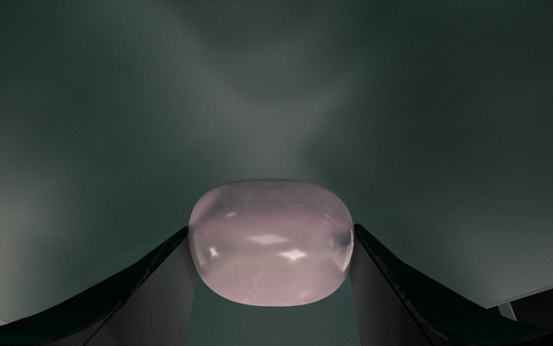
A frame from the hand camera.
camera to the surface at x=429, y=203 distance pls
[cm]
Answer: 24.7
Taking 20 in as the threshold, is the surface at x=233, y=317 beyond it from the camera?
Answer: No
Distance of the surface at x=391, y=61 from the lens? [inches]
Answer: 6.9
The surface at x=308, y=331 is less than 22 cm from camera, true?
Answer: No
